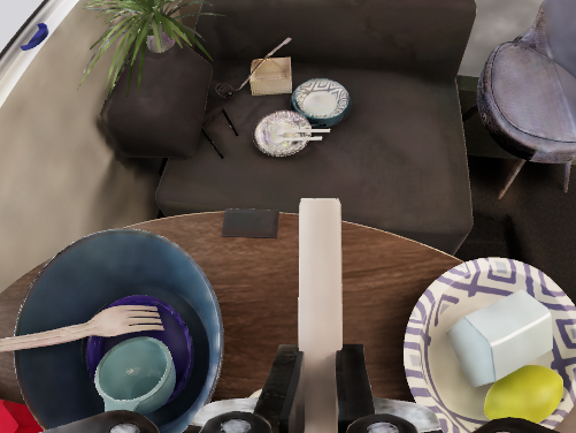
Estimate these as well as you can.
3D distance between the point at column 517, row 252 and the green plant @ column 144, row 2 (centimeters)	158.1
the blue measuring scoop @ column 140, row 364 depth (from camera) (centimeters)	30.7
the point at column 428, row 367 distance to camera (centimeters)	28.7
range to the wooden fork @ column 115, row 321 (centimeters)	29.7
the patterned bowl @ column 282, row 119 distance from viewpoint (centimeters)	127.9
relative depth the point at column 235, row 157 wrt the light blue milk carton @ column 477, row 342 (centimeters)	100.1
the green plant @ column 144, row 2 distance to camera (centimeters)	104.5
depth to the point at column 517, row 252 (centimeters)	143.7
